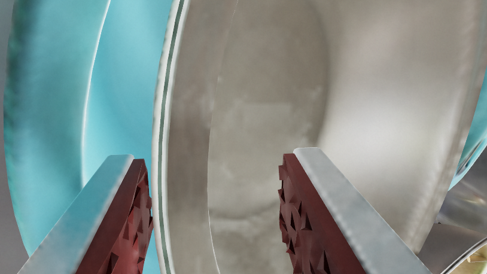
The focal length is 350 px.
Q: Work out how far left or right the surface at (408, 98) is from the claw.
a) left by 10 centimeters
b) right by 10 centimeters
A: b
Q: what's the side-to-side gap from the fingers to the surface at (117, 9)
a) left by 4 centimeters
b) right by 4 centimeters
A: a
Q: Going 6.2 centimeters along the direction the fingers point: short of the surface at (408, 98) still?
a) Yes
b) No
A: a
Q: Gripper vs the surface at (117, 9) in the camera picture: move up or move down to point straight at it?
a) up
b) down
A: a
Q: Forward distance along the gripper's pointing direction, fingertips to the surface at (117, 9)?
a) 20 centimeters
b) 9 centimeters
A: b
